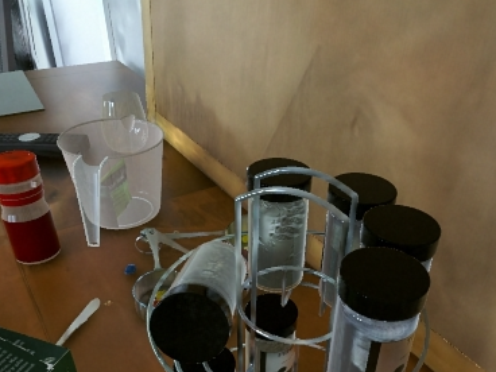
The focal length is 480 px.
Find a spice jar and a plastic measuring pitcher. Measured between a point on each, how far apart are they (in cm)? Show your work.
Spice jar: pixel (364, 321), depth ≈ 23.0 cm
Plastic measuring pitcher: pixel (105, 179), depth ≈ 60.7 cm
Offset across the image ≈ 28.6 cm
Depth offset = 60.7 - 23.0 = 37.7 cm
Total distance = √(offset across the image² + depth offset²) = √(28.6² + 37.7²) = 47.3 cm
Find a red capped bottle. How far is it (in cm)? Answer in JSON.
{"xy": [33, 213], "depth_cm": 56.3}
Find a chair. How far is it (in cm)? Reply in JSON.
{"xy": [6, 58], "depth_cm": 176.1}
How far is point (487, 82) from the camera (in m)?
0.362
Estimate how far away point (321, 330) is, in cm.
52.5
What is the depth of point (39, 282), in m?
0.570
